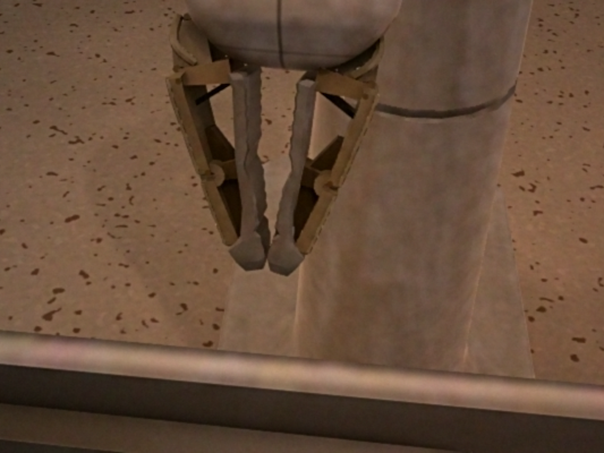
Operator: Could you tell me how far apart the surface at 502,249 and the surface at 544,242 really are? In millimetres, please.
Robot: Somewhere around 459 mm.
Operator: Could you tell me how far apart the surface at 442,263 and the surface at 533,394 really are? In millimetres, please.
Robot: Somewhere around 360 mm.
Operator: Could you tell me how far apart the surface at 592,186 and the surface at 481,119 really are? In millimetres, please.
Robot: Somewhere around 1079 mm.
